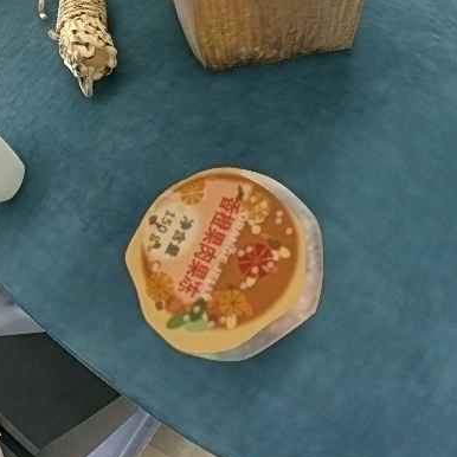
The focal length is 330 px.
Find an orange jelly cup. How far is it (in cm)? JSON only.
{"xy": [224, 277], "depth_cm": 14.4}
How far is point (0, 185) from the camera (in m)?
0.207
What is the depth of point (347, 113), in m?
0.207
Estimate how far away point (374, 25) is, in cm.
21.9
